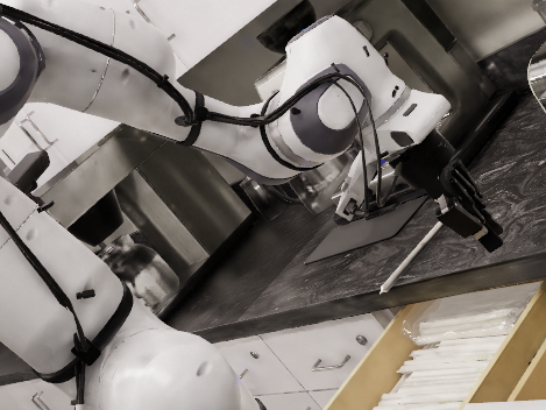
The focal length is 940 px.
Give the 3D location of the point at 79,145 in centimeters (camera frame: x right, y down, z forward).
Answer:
(-52.8, -16.6, 258.9)

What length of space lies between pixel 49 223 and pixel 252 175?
34.0 centimetres

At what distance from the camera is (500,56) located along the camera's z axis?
1.82 meters

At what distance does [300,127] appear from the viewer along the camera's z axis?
101.8 cm

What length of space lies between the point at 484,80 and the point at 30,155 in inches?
35.35

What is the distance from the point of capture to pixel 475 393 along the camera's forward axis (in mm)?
1187

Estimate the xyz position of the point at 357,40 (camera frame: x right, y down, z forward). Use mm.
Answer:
(99, -192, 1078)

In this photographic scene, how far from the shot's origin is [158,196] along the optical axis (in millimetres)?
2494

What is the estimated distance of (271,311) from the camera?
1833mm

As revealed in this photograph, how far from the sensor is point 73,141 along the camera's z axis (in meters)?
2.60

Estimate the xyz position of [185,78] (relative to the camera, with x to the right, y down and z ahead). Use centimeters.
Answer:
(-24.6, -35.8, 264.1)

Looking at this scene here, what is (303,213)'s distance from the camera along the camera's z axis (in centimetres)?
234.5

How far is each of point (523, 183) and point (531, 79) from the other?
0.700ft

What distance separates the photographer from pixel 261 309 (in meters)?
1.90

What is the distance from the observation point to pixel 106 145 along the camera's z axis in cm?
244.7
